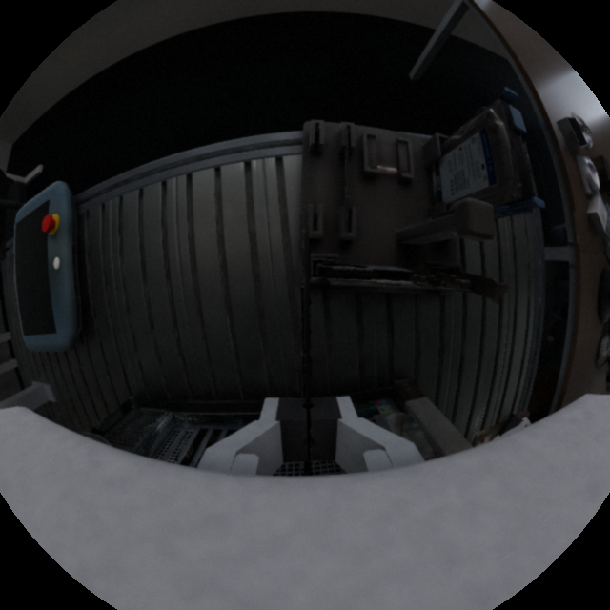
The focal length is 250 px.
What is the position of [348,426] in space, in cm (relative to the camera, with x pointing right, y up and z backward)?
(1.2, -3.4, -6.3)

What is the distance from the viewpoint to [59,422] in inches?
12.76

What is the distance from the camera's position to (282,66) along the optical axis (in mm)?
938

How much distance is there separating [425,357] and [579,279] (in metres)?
0.636

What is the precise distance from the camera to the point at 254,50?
2.976 feet

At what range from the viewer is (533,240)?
28.9 centimetres

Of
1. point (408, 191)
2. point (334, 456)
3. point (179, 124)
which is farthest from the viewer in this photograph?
point (179, 124)

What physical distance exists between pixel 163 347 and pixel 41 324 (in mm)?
265

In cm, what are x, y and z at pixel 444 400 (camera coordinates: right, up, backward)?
(21.7, -14.9, -32.2)

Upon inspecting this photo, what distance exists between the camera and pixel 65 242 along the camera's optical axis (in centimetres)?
23.8

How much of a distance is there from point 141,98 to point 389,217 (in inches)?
70.54

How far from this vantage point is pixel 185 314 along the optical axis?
0.295 meters

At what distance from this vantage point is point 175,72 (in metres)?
0.910

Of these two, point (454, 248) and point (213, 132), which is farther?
point (213, 132)

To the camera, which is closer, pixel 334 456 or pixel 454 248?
pixel 334 456

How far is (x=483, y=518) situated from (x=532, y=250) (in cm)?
47.3

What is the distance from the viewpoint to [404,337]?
1.000 feet

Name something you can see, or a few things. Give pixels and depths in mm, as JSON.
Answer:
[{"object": "teach pendant", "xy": [40, 222], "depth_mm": 226}, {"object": "hard drive", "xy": [464, 172], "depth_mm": 195}, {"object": "expansion card", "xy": [368, 274], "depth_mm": 209}, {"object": "green ram module", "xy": [307, 396], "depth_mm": 76}]
